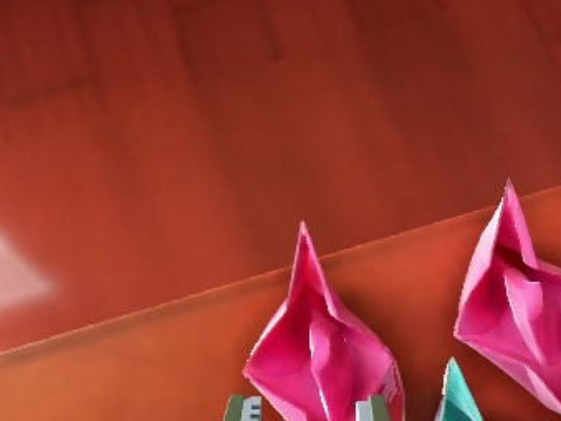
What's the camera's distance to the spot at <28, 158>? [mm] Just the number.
1062
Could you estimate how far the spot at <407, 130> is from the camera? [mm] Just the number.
1094
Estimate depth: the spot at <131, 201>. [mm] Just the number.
1048
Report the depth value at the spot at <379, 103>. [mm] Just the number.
1105
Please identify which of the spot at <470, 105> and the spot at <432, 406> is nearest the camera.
spot at <432, 406>
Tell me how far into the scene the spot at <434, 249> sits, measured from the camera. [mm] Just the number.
262
